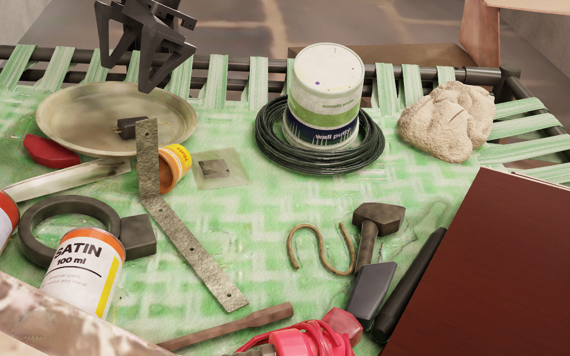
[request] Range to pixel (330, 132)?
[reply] around 816 mm
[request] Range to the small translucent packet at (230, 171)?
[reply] around 799 mm
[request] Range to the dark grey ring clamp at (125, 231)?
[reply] around 674 mm
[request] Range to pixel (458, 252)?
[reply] around 635 mm
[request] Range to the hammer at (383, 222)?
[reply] around 700 mm
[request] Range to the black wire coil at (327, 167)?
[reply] around 803 mm
